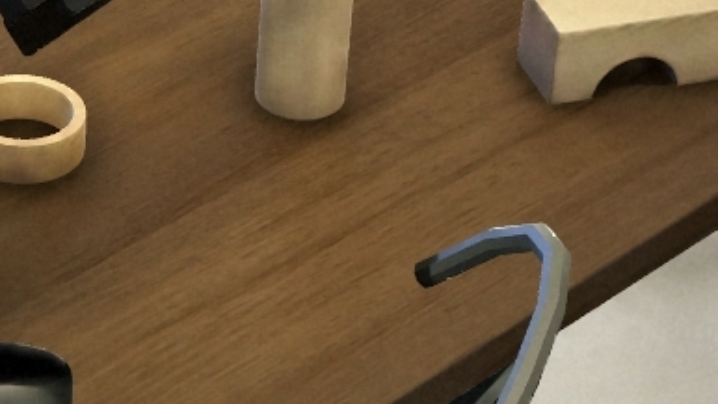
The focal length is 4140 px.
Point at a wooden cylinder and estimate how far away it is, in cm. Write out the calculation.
Pixel: (291, 26)
Edge pixels: (260, 8), (351, 14)
Span in the image = sqrt((351 - 260)^2 + (14 - 8)^2) = 91 px
True span: about 2.9 cm
Depth = focal length * true span / span in the image = 4140 * 2.9 / 91 = 131.9 cm
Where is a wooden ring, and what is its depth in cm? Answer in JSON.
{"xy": [54, 153], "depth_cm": 130.2}
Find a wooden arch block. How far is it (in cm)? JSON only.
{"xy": [622, 21], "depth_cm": 134.4}
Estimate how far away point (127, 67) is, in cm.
136.3
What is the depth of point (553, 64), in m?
1.346
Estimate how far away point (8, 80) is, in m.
1.326
